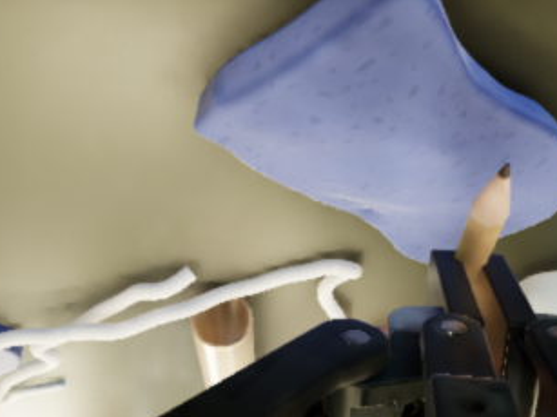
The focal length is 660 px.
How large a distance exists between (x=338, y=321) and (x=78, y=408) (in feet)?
0.966

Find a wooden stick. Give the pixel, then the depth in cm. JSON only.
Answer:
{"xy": [488, 220], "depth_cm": 13.6}

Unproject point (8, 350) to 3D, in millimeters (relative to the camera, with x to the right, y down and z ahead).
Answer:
(-108, 57, 274)

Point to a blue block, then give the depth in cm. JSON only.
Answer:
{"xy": [390, 127], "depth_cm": 16.5}

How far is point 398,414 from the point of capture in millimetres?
116

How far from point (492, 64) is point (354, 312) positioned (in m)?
0.157

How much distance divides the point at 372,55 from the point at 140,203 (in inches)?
3.94

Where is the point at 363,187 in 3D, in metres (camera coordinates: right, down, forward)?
(0.025, -0.006, 0.187)

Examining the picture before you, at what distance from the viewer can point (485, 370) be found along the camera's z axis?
107 millimetres

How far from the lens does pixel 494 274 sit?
0.148m

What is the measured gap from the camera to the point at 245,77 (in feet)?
0.509

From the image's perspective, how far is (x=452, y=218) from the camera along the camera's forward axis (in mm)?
209

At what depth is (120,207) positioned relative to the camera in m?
0.216

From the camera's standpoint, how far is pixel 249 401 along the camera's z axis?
0.323 feet

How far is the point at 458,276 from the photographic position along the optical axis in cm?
14.6
